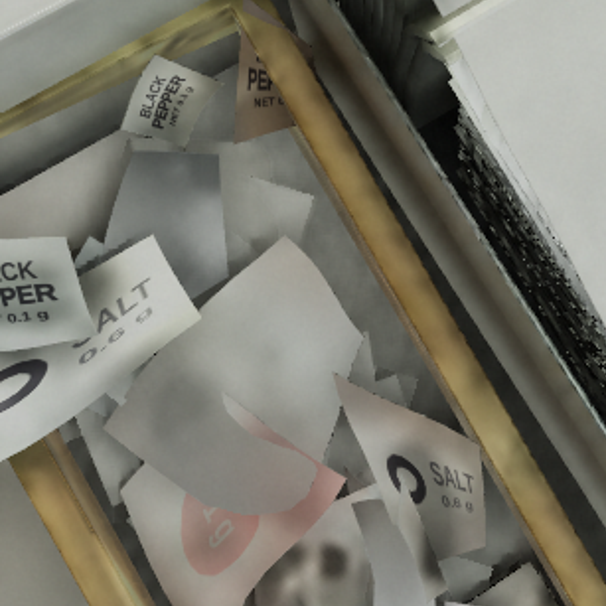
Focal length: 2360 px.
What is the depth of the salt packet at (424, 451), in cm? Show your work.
Actual size ≈ 2.0 cm
Edges: (373, 474), (463, 435)
Size in pixels = √((463 - 373)² + (474 - 435)²) = 98 px
Depth = focal length · actual size / size in pixels = 2360 · 2.0 / 98 = 48.2 cm
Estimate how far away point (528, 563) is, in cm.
47.6
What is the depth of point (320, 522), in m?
0.474
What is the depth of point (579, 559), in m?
0.465
